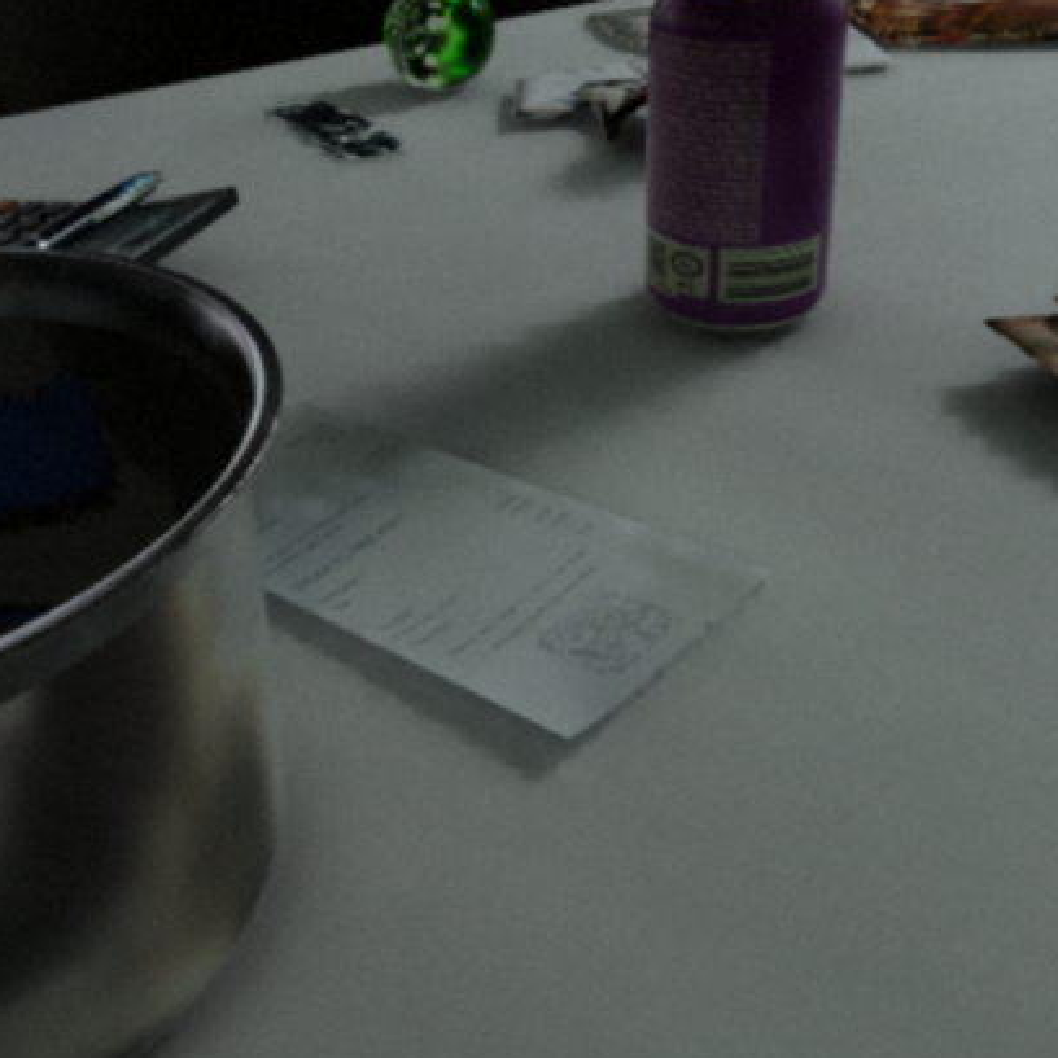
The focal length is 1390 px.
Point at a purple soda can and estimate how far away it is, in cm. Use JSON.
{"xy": [706, 221], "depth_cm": 47.7}
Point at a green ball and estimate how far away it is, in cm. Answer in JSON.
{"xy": [423, 50], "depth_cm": 77.7}
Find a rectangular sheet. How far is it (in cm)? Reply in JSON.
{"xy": [587, 600], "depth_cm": 35.9}
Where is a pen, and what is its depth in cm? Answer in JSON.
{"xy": [63, 234], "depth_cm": 55.3}
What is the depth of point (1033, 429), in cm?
42.5
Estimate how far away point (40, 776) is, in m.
0.205
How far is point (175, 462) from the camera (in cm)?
31.3
